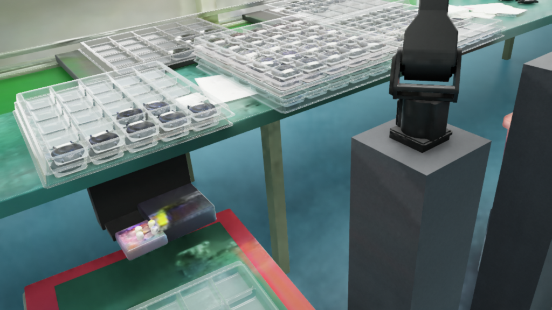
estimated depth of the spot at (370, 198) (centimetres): 70.1
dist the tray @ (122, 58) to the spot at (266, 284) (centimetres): 61.0
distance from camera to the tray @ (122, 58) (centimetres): 102.0
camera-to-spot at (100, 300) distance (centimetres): 71.9
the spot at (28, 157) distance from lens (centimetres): 69.5
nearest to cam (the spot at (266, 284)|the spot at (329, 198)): spot at (266, 284)
